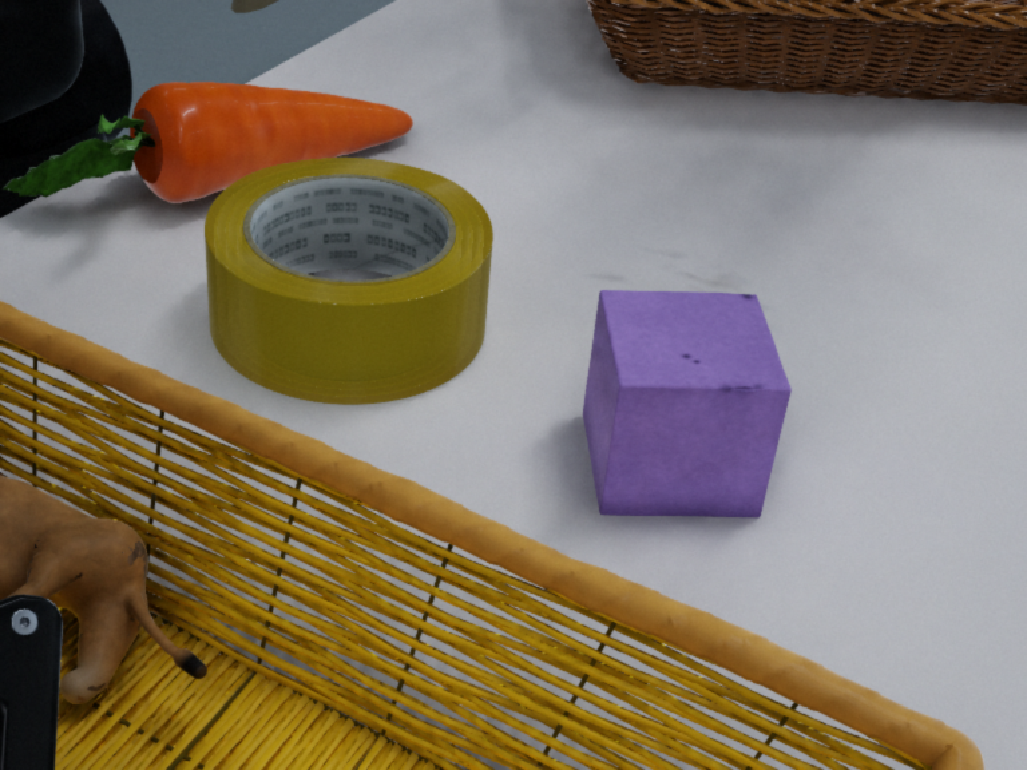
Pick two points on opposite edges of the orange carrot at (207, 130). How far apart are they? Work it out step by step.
Physical size ≈ 5.0 cm
Opposite edges: (207, 81), (207, 194)
Size in the image = 194 - 81 = 113 px
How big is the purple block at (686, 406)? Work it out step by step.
Physical size ≈ 8.0 cm
Opposite edges: (685, 515), (689, 291)
Size in the image = √((689 - 685)² + (515 - 291)²) = 224 px
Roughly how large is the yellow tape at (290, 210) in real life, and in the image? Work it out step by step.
Physical size ≈ 10.6 cm
Opposite edges: (207, 281), (489, 281)
Size in the image = 489 - 207 = 282 px
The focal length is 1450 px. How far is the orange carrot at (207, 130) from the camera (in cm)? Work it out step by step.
Depth = focal length · physical size / size in the image = 1450 · 5.0 / 113 = 64.2 cm
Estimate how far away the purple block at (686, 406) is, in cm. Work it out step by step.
Depth = focal length · physical size / size in the image = 1450 · 8.0 / 224 = 51.8 cm
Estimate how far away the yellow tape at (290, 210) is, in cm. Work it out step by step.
Depth = focal length · physical size / size in the image = 1450 · 10.6 / 282 = 54.5 cm
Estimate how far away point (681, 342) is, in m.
0.50
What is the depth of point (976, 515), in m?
0.53
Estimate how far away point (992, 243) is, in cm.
69.0
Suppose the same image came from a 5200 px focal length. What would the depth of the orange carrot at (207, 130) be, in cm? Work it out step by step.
Depth = focal length · physical size / size in the image = 5200 · 5.0 / 113 = 230.1 cm
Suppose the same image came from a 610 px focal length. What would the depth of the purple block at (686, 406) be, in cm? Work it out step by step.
Depth = focal length · physical size / size in the image = 610 · 8.0 / 224 = 21.8 cm
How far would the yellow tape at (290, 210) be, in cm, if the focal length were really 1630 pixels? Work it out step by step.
Depth = focal length · physical size / size in the image = 1630 · 10.6 / 282 = 61.3 cm
